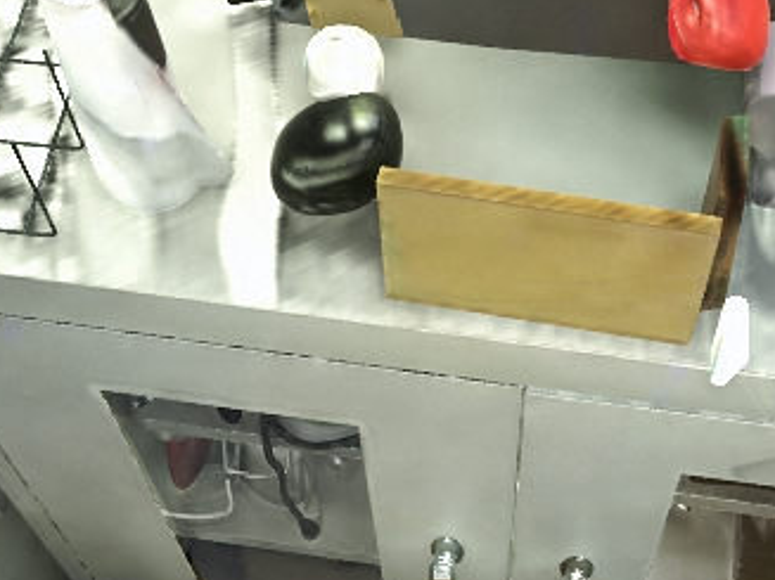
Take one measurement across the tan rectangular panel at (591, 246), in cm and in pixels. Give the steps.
Real size ≈ 21.7 cm
Opposite edges: (384, 276), (738, 226)
Size in pixels = √((738 - 384)² + (276 - 226)²) = 358 px
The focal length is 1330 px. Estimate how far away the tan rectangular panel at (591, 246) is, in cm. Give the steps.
Distance from the camera = focal length · real size / size in pixels = 1330 · 21.7 / 358 = 80.6 cm
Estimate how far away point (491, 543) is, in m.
1.124
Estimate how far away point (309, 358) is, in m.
0.885
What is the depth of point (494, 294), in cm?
81.1
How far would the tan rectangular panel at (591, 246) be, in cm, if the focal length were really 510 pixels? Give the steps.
Distance from the camera = focal length · real size / size in pixels = 510 · 21.7 / 358 = 30.9 cm
